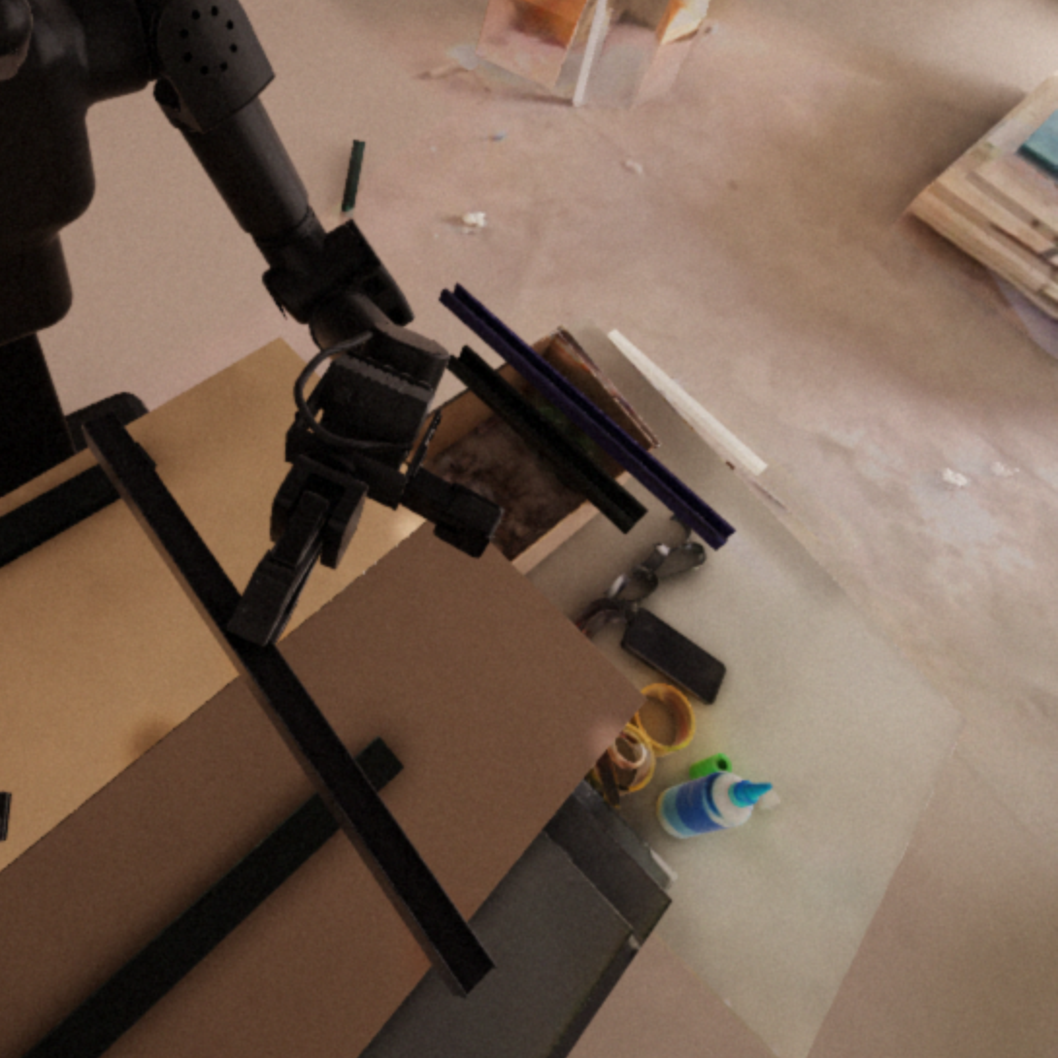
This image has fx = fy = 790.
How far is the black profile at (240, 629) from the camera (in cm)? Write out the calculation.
Physical span ≈ 43.8 cm
Opposite edges: (99, 417), (477, 984)
Apparent span = √((477 − 99)² + (984 − 417)²) = 681 px
Depth = focal length × physical span / apparent span = 790 × 43.8 / 681 = 50.8 cm
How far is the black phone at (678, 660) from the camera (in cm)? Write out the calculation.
Physical span ≈ 15.3 cm
Opposite edges: (628, 625), (719, 689)
Apparent span = √((719 − 628)² + (689 − 625)²) = 111 px
Depth = focal length × physical span / apparent span = 790 × 15.3 / 111 = 108.9 cm
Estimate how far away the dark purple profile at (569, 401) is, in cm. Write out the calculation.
Physical span ≈ 51.8 cm
Opposite edges: (443, 289), (727, 541)
Apparent span = √((727 − 443)² + (541 − 289)²) = 380 px
Depth = focal length × physical span / apparent span = 790 × 51.8 / 380 = 107.7 cm
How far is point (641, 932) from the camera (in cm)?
76.1
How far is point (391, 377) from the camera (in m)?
0.651
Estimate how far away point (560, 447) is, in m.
1.055
